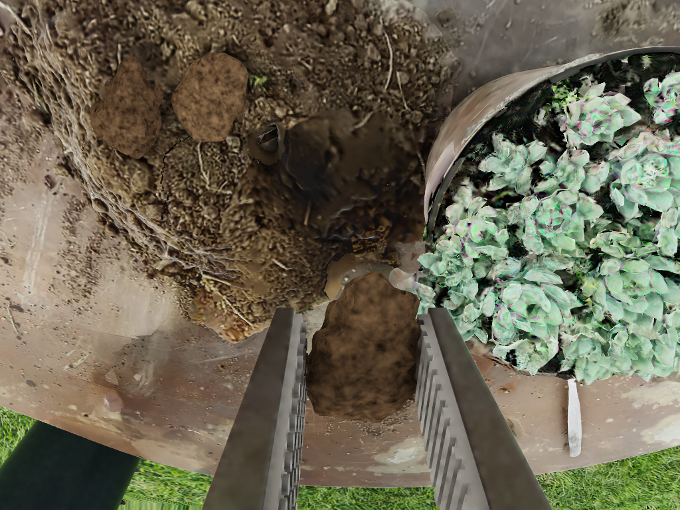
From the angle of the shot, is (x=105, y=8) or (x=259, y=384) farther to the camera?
(x=105, y=8)

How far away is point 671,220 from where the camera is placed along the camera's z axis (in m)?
0.132

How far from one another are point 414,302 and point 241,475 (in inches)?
1.96

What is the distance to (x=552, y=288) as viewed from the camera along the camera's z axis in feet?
0.465

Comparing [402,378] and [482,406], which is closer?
[482,406]

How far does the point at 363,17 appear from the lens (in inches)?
8.47

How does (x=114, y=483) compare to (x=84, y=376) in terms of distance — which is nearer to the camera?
(x=84, y=376)

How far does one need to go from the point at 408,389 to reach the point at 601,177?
0.092 meters

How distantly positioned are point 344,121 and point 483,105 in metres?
0.073

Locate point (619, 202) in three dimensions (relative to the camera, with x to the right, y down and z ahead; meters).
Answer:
(0.089, -0.017, 0.131)

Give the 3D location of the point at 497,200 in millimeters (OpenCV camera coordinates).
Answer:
(62, -21, 162)

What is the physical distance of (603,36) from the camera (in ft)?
0.730

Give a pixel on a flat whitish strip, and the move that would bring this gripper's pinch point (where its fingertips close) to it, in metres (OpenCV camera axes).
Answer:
(572, 419), offset (0.206, 0.125, 0.265)

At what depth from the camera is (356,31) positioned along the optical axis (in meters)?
0.216

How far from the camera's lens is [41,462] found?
1.611 feet

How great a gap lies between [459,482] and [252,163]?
0.722ft

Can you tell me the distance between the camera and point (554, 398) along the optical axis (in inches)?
14.55

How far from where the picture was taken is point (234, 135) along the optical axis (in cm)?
24.5
